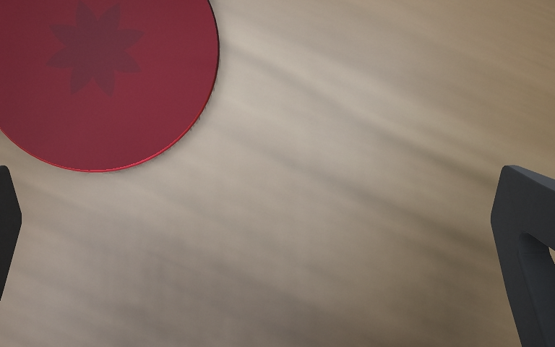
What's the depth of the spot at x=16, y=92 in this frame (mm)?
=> About 227 millimeters from the camera.
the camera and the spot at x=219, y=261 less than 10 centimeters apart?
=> no
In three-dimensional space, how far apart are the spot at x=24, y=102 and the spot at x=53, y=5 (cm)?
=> Just about 3.7 centimeters.
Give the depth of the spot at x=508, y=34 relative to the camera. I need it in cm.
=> Approximately 23.4 centimeters.
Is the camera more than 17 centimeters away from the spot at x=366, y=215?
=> yes
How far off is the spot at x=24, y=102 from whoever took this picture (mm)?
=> I'd say 226 millimeters.
